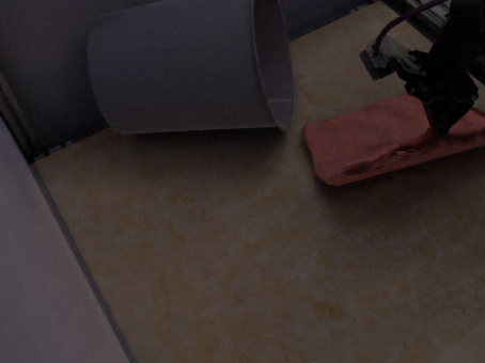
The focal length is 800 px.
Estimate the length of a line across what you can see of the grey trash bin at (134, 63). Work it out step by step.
Physical size ≈ 34.8 cm
Opposite edges: (87, 68), (291, 63)
Apparent size = √((291 − 87)² + (68 − 63)²) = 204 px
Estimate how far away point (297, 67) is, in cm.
143.4
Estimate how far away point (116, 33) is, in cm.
121.6
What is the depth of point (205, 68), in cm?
117.8
